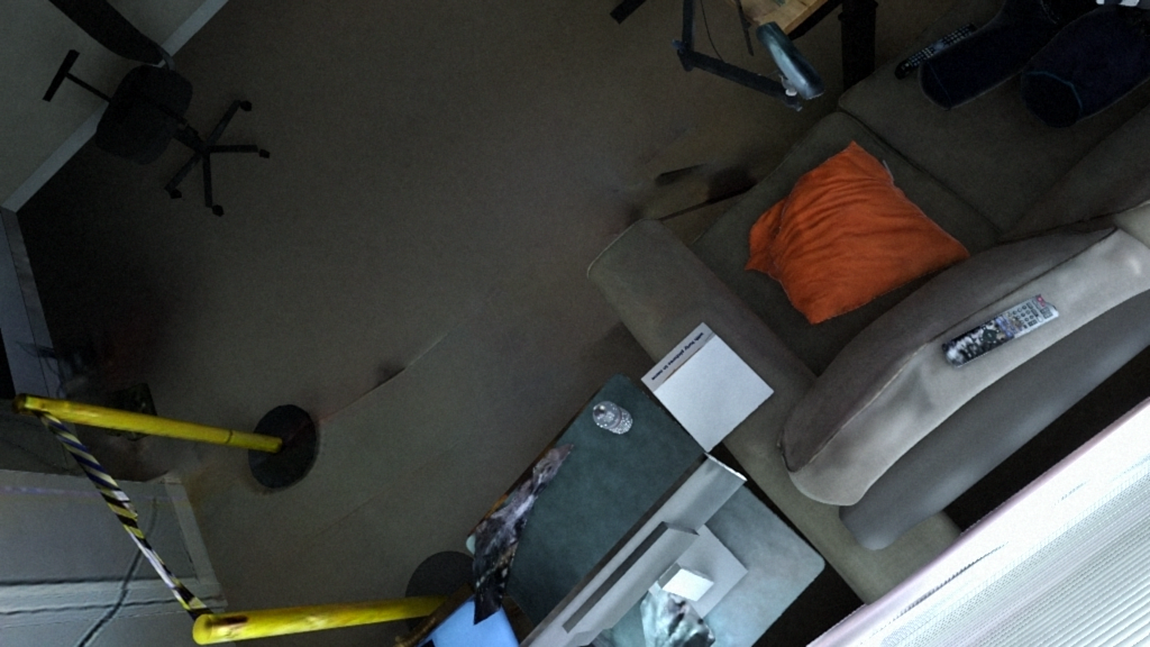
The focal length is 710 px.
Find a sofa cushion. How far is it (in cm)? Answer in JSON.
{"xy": [877, 398], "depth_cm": 128.5}
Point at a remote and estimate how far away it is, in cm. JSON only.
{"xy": [1025, 318], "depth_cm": 123.6}
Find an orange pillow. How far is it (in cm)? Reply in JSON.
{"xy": [852, 207], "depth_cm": 168.5}
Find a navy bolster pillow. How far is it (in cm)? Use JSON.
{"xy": [1096, 66], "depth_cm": 151.6}
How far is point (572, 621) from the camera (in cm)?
130.9
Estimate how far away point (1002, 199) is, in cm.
170.6
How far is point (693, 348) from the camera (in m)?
1.63
